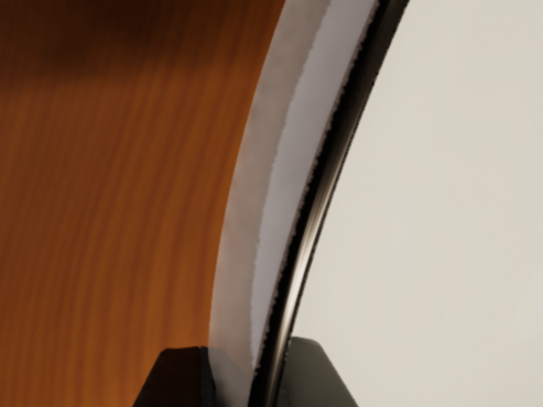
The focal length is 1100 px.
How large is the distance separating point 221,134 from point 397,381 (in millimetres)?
99

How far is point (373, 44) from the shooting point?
7.0cm

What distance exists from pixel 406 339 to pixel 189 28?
8.9 centimetres

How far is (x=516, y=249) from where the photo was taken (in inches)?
6.44

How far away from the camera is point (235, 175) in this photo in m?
0.091

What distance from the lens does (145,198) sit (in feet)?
0.758

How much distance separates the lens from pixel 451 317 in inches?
6.23

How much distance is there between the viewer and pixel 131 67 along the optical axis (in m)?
0.207

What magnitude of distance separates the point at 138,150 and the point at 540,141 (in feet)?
0.306

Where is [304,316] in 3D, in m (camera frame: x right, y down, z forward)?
(0.004, 0.013, 0.125)

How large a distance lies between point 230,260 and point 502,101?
6.4 cm

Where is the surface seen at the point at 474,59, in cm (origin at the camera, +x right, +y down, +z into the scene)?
(2.4, -1.7, 13.1)

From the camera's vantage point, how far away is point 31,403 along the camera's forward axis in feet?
0.782

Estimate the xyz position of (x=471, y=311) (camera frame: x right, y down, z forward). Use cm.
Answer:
(2.9, 1.6, 16.3)

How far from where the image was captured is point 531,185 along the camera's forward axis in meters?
0.157

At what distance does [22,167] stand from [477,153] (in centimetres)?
9.2

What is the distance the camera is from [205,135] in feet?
0.772
